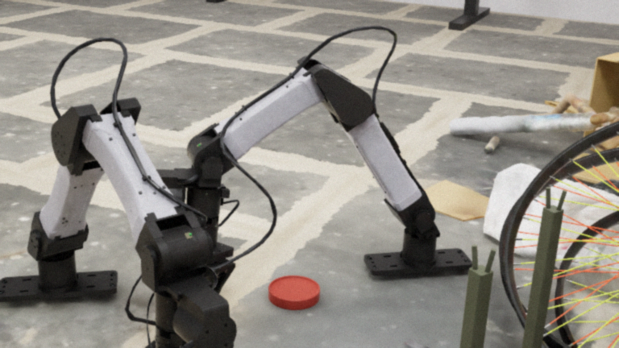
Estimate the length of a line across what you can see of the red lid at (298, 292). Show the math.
Real size ≈ 9.0 cm
Edge pixels: (268, 292), (319, 292)
Size in the image = 319 - 268 = 51 px
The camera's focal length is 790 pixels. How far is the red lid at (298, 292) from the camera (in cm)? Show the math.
Distance from the camera = focal length · real size / size in the image = 790 · 9.0 / 51 = 139.4 cm
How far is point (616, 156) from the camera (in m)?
1.493
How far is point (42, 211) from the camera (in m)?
1.274
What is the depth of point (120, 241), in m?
1.590
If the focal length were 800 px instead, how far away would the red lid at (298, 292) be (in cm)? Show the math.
Distance from the camera = focal length · real size / size in the image = 800 · 9.0 / 51 = 141.2 cm
